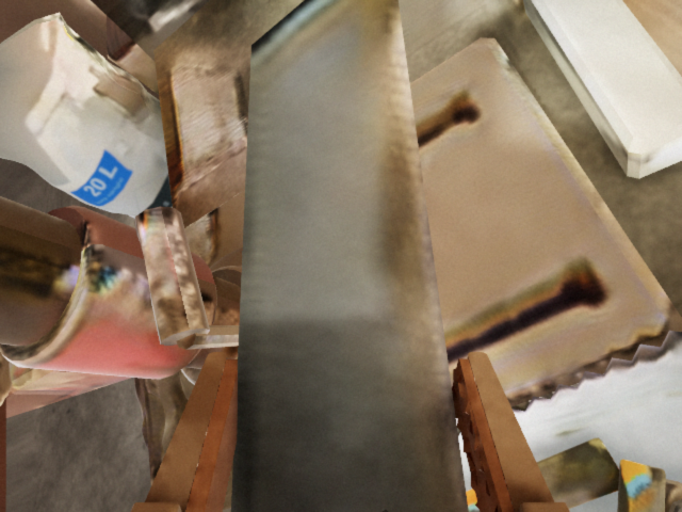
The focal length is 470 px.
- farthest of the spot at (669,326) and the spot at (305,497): The spot at (669,326).
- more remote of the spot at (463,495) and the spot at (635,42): The spot at (635,42).
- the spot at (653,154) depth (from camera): 22.2 cm.
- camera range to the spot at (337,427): 10.2 cm.
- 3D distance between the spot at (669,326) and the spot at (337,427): 15.0 cm.
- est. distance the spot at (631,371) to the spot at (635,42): 16.2 cm.
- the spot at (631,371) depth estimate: 18.1 cm.
